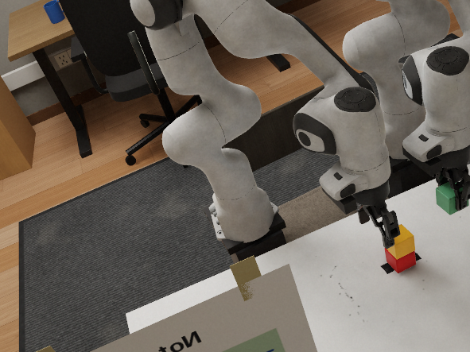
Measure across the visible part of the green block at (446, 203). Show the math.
Actual span ≈ 6.7 cm
Edge pixels: (442, 184), (449, 215)
Span in pixels = √((449 − 442)² + (215 − 184)²) = 32 px
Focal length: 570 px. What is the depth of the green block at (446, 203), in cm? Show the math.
Distance = focal length × actual span / span in pixels = 570 × 6.7 / 32 = 119.3 cm
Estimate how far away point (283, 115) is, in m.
1.581
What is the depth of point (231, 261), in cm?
237.5
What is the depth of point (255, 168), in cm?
165.5
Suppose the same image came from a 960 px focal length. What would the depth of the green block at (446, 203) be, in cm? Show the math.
Distance = focal length × actual span / span in pixels = 960 × 6.7 / 32 = 201.0 cm
